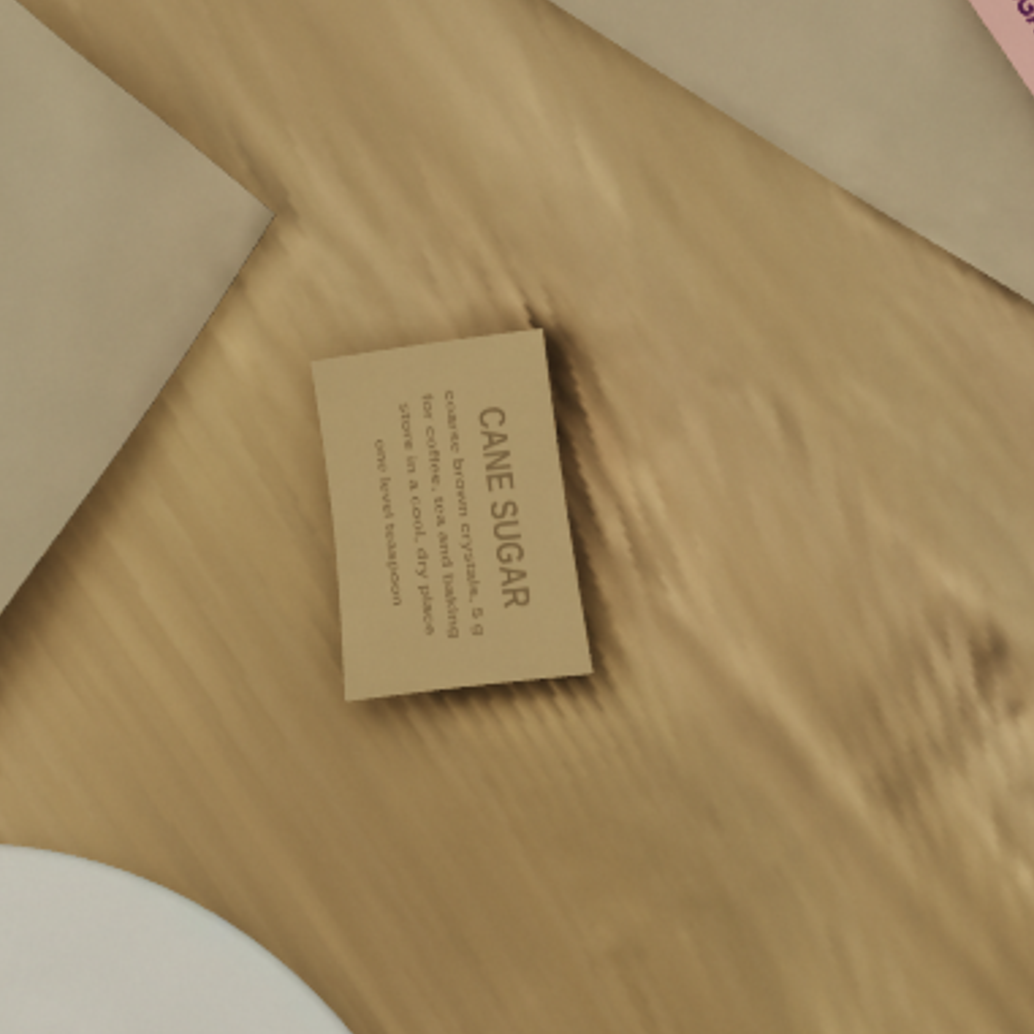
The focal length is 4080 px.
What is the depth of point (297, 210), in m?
0.71
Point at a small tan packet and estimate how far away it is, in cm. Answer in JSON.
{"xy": [498, 535], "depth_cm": 69.8}
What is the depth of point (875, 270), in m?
0.69
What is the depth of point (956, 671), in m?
0.68
